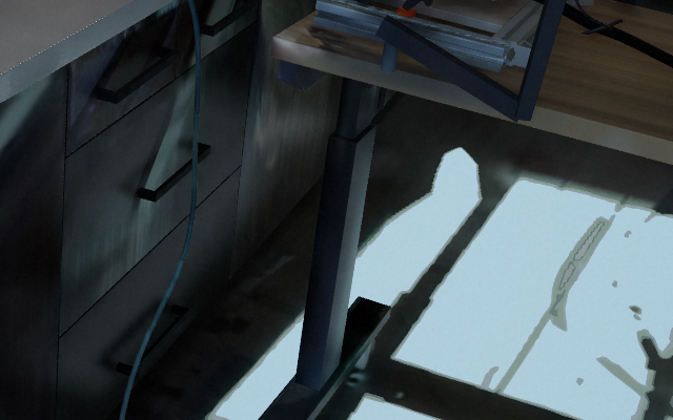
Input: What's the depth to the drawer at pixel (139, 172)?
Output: 7.0 ft.
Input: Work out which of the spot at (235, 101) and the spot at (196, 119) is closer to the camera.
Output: The spot at (196, 119).
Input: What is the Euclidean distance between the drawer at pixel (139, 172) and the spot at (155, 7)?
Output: 0.9 ft.
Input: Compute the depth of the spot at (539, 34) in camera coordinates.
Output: 5.2 ft.
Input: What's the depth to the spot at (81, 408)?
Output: 7.1 ft.
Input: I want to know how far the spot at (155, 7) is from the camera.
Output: 6.6 ft.
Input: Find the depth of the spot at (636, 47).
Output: 6.5 ft.
